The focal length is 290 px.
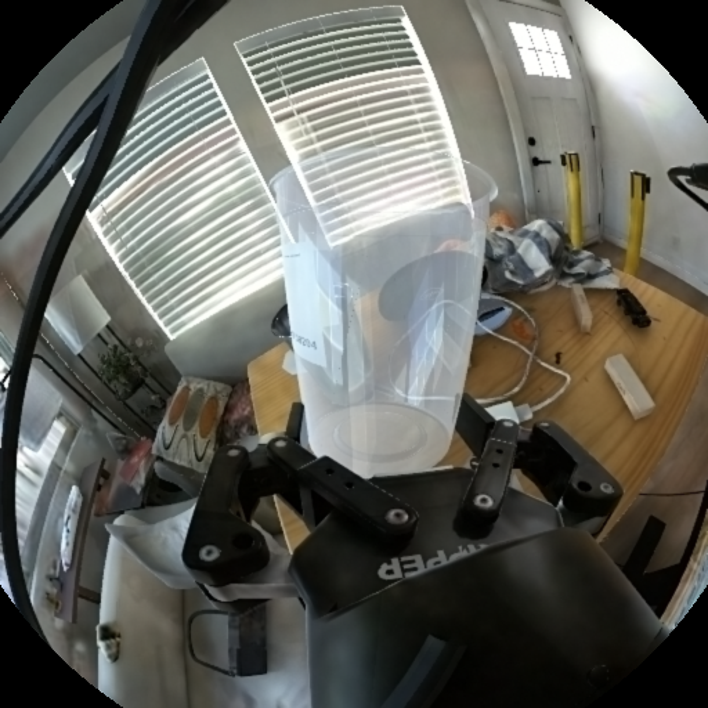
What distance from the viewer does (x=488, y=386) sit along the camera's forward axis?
291 mm

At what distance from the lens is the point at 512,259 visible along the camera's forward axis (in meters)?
0.347

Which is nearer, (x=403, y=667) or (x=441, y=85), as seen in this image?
(x=403, y=667)

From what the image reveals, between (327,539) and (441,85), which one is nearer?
(327,539)

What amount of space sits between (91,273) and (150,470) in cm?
106.0

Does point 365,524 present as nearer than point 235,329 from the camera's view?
Yes

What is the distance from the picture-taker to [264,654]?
0.479 meters

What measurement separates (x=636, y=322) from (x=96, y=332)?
1.704 meters

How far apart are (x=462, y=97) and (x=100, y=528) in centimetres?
309.8

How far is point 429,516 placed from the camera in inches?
2.86

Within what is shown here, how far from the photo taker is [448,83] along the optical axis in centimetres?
101.0

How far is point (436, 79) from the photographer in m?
0.989

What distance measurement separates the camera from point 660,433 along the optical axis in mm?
159

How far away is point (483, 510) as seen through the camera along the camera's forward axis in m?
0.066

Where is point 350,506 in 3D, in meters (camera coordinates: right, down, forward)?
(-0.001, 0.041, 0.072)

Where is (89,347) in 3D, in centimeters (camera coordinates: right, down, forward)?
(-159.9, -3.8, 124.4)

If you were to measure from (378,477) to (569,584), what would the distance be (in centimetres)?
7.2

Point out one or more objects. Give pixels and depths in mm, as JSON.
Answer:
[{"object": "square panel", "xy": [86, 321], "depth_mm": 918}, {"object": "patterned cushion", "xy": [199, 421], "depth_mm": 1101}, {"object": "grey striped cloth", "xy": [535, 259], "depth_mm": 325}, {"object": "wooden block", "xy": [587, 314], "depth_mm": 270}, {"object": "white charging cable", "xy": [526, 412], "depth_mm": 231}, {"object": "yellow post", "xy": [636, 208], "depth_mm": 610}]
